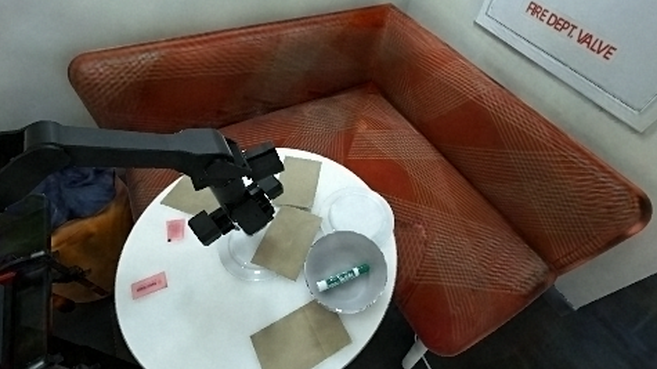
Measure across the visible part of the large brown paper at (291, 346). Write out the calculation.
True span ≈ 16.8 cm
Edges: (260, 365), (341, 319)
Span in pixels = √((341 - 260)² + (365 - 319)²) = 93 px
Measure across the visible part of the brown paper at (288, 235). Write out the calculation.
True span ≈ 16.1 cm
Edges: (273, 271), (300, 210)
Span in pixels = √((300 - 273)² + (271 - 210)²) = 67 px
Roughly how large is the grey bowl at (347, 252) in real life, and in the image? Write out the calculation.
True span ≈ 16.7 cm
Edges: (345, 231), (345, 313)
Span in pixels = 313 - 231 = 82 px
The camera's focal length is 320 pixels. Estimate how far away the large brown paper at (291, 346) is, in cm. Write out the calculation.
Distance from the camera = focal length · true span / span in pixels = 320 · 16.8 / 93 = 57.8 cm
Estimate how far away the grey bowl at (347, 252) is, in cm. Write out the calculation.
Distance from the camera = focal length · true span / span in pixels = 320 · 16.7 / 82 = 65.2 cm
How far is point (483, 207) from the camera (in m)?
1.19
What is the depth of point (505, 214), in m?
1.18
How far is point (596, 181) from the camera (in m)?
0.91
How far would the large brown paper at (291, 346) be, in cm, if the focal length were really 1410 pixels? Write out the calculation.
Distance from the camera = focal length · true span / span in pixels = 1410 · 16.8 / 93 = 254.7 cm
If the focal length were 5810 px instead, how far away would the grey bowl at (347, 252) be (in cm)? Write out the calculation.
Distance from the camera = focal length · true span / span in pixels = 5810 · 16.7 / 82 = 1183.3 cm
